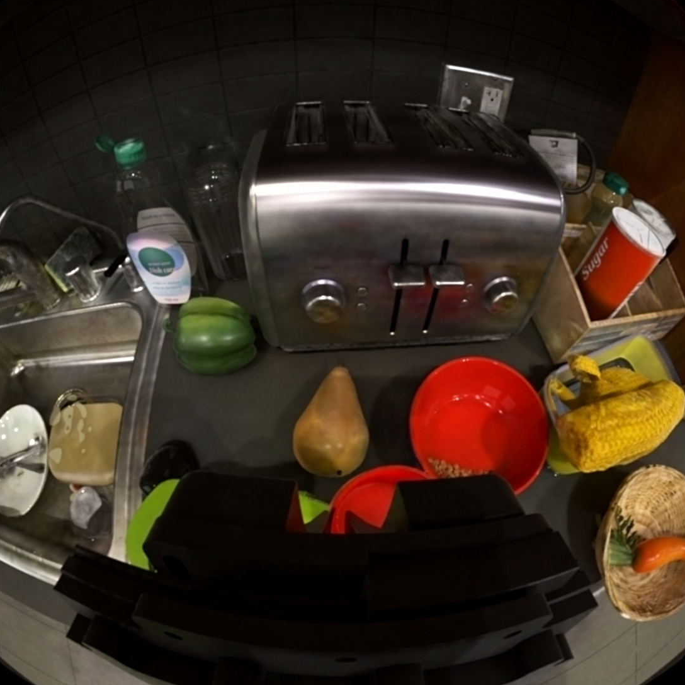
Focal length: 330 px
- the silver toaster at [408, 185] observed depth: 0.218 m
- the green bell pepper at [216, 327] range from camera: 0.292 m
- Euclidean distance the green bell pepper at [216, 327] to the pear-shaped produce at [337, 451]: 0.159 m
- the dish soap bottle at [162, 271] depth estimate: 0.329 m
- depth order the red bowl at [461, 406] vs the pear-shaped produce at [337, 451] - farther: the red bowl
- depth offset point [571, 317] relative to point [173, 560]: 0.278 m
